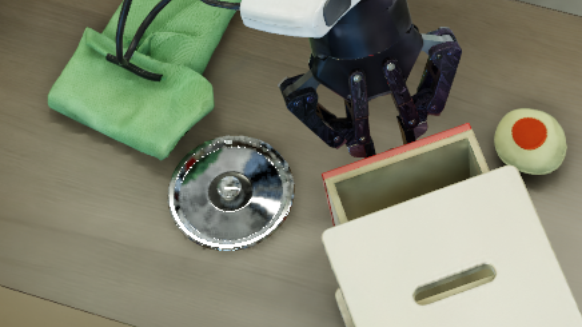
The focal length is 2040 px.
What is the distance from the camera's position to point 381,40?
1.430 m

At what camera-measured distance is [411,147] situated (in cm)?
148.5

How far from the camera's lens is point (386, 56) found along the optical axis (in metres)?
1.469

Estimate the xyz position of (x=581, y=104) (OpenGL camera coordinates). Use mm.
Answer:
(226, 46, -1591)

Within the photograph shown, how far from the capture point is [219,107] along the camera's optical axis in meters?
1.626

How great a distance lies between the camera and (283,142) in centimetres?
160.5

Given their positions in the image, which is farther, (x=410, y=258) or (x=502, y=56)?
(x=502, y=56)

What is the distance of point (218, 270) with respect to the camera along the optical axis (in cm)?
156.2

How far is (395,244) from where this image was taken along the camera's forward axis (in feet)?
4.707

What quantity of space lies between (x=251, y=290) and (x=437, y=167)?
0.566ft

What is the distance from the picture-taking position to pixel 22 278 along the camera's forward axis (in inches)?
62.08

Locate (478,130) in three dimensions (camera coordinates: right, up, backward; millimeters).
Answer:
(146, 26, -1591)

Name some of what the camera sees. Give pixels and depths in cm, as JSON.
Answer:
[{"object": "silver pot lid", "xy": [211, 192], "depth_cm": 158.8}, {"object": "pale yellow ball", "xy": [529, 136], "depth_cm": 154.6}, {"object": "wooden box", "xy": [447, 235], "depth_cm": 143.4}]

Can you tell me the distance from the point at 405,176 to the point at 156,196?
0.693ft

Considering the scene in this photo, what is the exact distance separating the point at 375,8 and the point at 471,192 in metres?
0.149

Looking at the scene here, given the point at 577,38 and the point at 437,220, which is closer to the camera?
the point at 437,220

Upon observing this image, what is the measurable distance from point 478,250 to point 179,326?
0.833 feet

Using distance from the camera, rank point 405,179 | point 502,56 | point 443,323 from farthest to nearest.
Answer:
point 502,56 > point 405,179 > point 443,323
